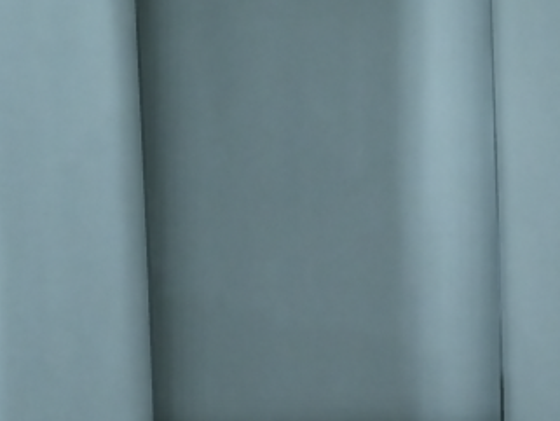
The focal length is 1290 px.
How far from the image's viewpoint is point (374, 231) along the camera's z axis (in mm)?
158

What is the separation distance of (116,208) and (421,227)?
4.0cm

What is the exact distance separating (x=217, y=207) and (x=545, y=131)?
4.4cm

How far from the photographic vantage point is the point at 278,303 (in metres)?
0.158

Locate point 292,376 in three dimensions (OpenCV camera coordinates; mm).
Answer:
(2, 20, 158)

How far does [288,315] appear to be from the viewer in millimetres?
158

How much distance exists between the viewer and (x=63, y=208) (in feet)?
0.374

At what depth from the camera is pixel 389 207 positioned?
15.8cm

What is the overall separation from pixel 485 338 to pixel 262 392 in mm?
28

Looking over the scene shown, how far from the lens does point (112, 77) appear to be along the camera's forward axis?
0.140 m

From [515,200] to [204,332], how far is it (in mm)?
41

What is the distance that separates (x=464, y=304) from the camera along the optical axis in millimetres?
158

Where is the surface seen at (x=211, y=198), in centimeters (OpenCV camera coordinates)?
(-0.8, -0.1, 15.7)

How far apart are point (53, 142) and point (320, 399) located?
0.198 feet

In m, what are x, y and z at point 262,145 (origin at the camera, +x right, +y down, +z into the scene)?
(-0.002, -0.008, 0.157)

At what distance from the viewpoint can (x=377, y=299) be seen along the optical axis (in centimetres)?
15.8

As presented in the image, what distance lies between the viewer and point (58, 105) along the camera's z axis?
0.114 m
